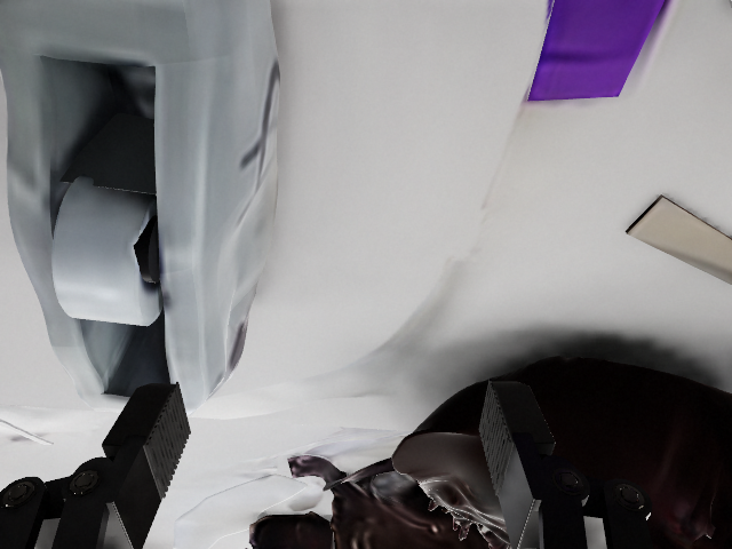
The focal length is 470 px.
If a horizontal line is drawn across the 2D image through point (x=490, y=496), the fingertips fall above it.
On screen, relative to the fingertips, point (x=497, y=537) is lower.
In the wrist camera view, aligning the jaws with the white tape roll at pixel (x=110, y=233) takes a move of 67 millimetres to the left and 24 millimetres up.
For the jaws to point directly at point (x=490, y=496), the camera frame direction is down.
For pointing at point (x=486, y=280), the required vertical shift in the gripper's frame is down.
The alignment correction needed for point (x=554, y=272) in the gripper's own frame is 112 millimetres to the right and 49 millimetres down.
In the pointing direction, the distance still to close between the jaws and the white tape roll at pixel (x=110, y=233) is 42 millimetres.
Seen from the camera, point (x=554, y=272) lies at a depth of 261 millimetres.
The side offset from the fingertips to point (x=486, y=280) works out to 76 millimetres to the right.
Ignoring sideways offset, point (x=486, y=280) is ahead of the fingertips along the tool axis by 146 millimetres.
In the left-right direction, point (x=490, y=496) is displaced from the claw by 97 millimetres to the right.
